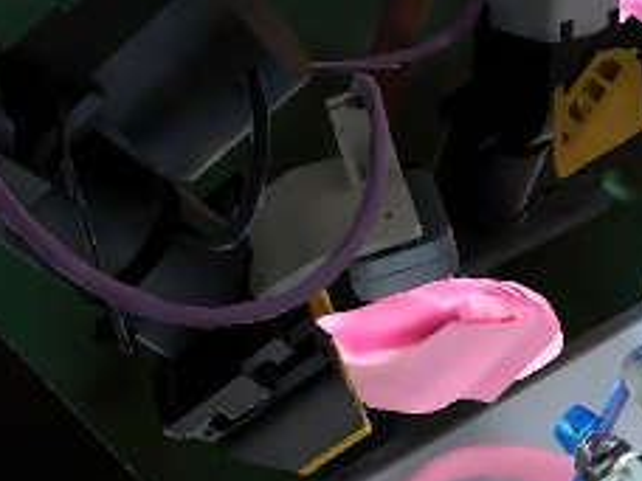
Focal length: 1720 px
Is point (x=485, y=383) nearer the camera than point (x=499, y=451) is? yes
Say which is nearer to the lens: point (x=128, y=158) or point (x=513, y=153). point (x=128, y=158)
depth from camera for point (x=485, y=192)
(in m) 1.048 meters
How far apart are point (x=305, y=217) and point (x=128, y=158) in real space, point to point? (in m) 0.075 meters
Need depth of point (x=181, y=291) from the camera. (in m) 0.639 meters
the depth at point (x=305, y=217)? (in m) 0.655 meters
